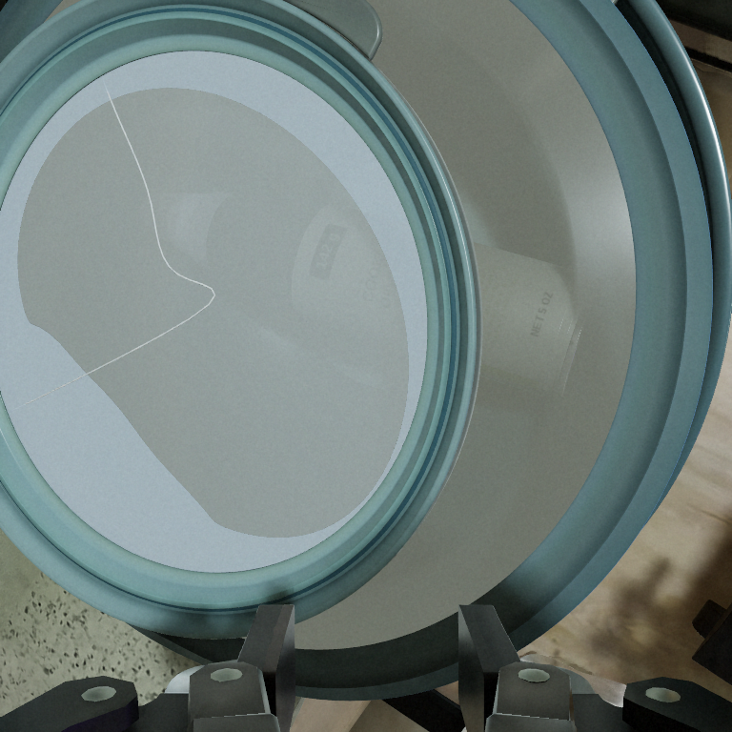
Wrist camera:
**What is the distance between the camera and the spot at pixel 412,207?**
9.9 inches.

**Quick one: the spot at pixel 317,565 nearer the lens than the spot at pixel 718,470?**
Yes.

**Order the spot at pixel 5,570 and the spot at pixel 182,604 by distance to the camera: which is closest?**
The spot at pixel 182,604.

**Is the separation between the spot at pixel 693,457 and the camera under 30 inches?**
No.

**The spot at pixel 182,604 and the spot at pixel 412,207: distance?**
6.4 inches.

